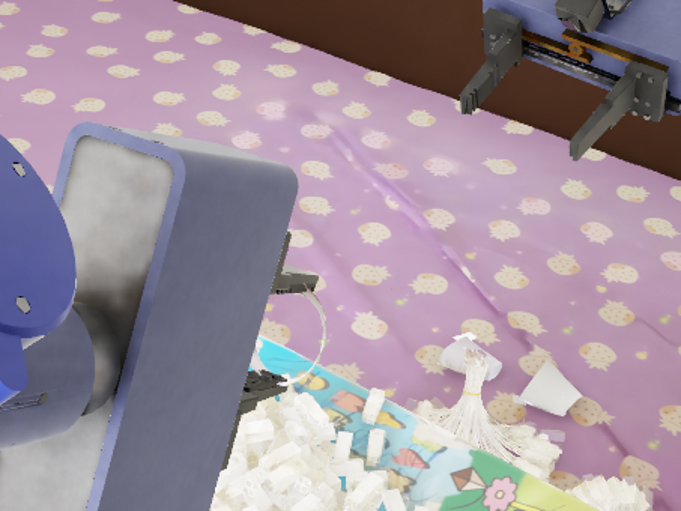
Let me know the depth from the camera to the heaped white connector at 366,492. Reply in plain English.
About 73.2 cm from the camera.
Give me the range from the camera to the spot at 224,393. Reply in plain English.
Its depth is about 43.5 cm.
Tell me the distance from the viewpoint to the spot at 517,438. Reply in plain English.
The camera is 117.0 cm from the spot at 517,438.
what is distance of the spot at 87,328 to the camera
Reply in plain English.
Roughly 36.3 cm.
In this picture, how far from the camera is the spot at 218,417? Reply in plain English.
43.7 cm from the camera.
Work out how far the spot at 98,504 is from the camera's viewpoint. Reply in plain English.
Roughly 37.7 cm.
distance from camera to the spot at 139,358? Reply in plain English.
The spot at 139,358 sits about 37.2 cm away.
